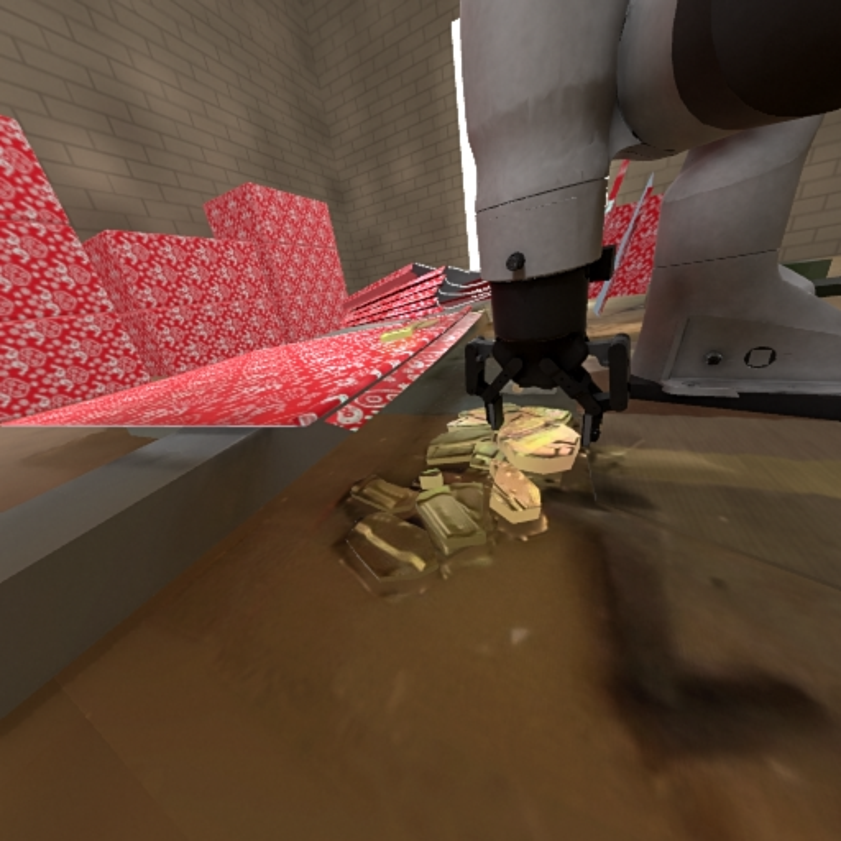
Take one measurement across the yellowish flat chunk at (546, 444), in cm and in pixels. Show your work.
Real size ~ 7.5 cm
Endpoints: (501, 448), (579, 442)
Size in pixels = sqrt((579 - 501)**2 + (448 - 442)**2) = 78 px
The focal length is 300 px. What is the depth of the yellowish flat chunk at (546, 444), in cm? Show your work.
Distance = focal length * real size / size in pixels = 300 * 7.5 / 78 = 28.8 cm
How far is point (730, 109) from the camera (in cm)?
12.2
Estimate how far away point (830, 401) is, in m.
0.281
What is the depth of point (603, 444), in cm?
30.8
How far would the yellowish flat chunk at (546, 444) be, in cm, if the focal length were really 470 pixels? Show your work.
Distance = focal length * real size / size in pixels = 470 * 7.5 / 78 = 45.2 cm
